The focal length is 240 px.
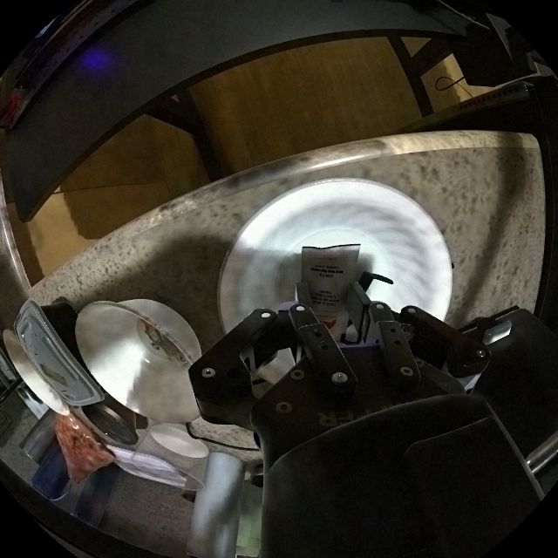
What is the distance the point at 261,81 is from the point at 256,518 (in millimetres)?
1433

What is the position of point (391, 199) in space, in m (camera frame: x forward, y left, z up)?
(0.132, -0.071, 0.050)

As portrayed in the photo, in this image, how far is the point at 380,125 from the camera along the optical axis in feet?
2.727

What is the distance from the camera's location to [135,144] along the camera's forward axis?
26.26 inches

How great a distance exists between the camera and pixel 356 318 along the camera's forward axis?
0.477 feet

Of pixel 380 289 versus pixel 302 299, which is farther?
pixel 380 289

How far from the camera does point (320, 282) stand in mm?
161

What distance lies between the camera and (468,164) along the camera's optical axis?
0.151 m

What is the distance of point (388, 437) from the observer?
3.4 centimetres

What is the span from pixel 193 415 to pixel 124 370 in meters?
0.100

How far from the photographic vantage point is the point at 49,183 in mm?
181

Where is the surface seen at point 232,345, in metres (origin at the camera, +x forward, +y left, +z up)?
(0.095, 0.020, -0.028)

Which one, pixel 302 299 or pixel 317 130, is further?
pixel 317 130

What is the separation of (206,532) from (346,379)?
37.5 centimetres

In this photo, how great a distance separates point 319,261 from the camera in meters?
0.155

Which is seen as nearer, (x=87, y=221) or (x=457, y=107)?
(x=457, y=107)

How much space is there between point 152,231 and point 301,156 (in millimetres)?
145
